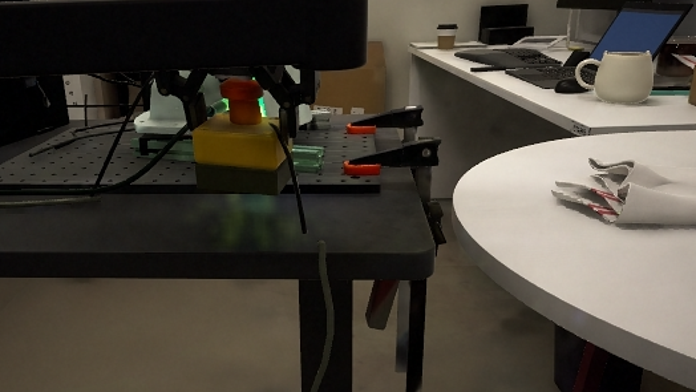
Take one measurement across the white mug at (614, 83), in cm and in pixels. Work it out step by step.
True size ≈ 10.7 cm
Edge pixels: (614, 51), (614, 101)
Apparent size = 101 - 51 = 50 px
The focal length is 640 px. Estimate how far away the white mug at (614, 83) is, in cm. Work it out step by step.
Distance from the camera = focal length * true size / apparent size = 640 * 10.7 / 50 = 137.0 cm
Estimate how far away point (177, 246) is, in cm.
54.6
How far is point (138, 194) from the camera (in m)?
0.691
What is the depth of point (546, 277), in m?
0.593
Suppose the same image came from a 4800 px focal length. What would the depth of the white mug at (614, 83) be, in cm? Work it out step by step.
Distance from the camera = focal length * true size / apparent size = 4800 * 10.7 / 50 = 1027.2 cm
